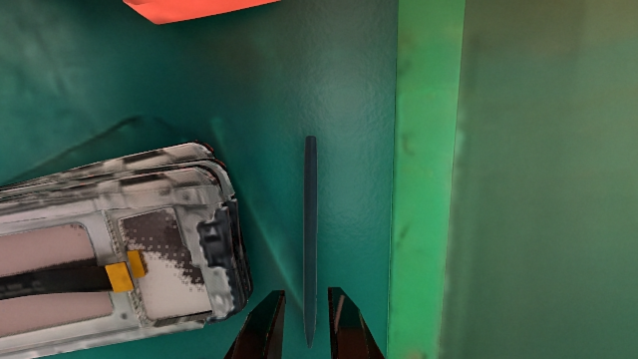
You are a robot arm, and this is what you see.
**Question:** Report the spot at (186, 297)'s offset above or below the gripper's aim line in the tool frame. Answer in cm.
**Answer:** Down 1.9 cm

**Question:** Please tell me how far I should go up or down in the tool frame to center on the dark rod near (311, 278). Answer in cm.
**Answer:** Down 1.9 cm

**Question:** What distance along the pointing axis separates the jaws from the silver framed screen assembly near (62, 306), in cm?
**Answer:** Roughly 1.3 cm

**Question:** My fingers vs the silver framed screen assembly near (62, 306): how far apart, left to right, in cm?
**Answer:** Left 10.9 cm

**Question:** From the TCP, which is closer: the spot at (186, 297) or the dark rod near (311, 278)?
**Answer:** The dark rod

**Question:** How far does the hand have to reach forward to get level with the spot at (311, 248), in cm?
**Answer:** Roughly 3.3 cm

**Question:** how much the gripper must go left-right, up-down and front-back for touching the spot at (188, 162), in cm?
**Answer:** Left 5.3 cm, up 4.0 cm, forward 3.5 cm

